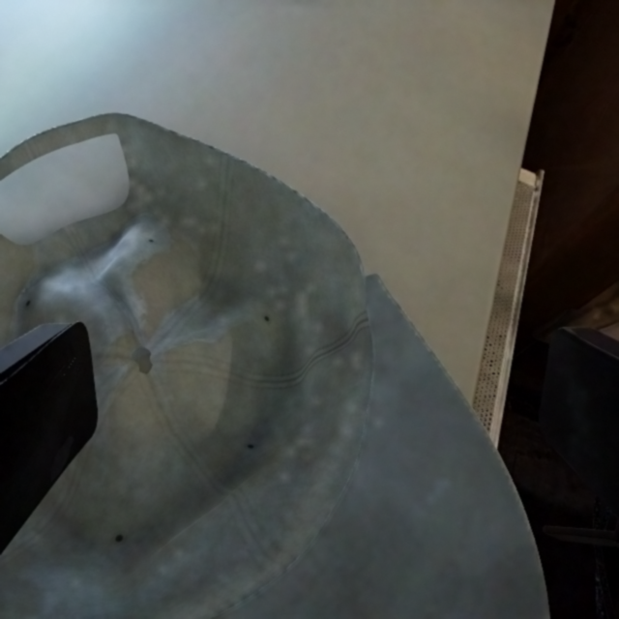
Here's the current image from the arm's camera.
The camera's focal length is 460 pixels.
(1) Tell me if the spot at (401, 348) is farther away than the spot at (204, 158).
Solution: No
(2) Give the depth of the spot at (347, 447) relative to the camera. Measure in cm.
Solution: 17.1cm
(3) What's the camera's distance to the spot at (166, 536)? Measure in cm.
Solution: 19.5cm
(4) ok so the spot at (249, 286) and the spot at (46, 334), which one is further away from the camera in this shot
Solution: The spot at (249, 286)
